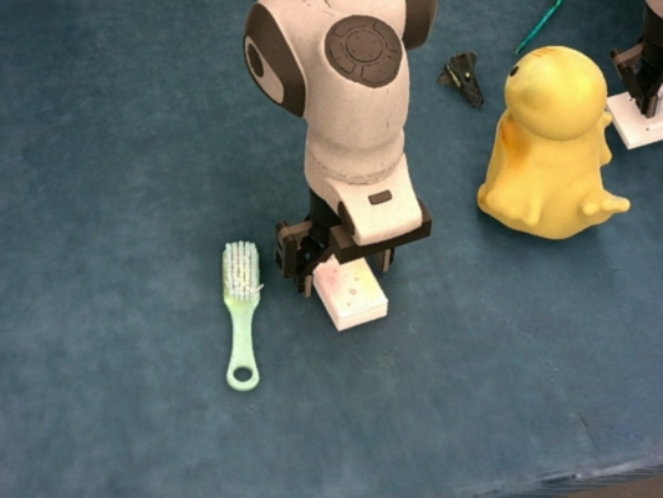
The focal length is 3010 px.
The Euclidean distance from the green pencil at x=545, y=19 to the light green brush at x=246, y=293 measures 1.6 ft.
The camera sees the black staple remover at x=465, y=87 at a depth of 9.9 ft.
The distance between the lens and the green pencil at x=545, y=19 is 10.2 ft.
Point x=590, y=87 lies at roughly 9.2 ft from the camera.
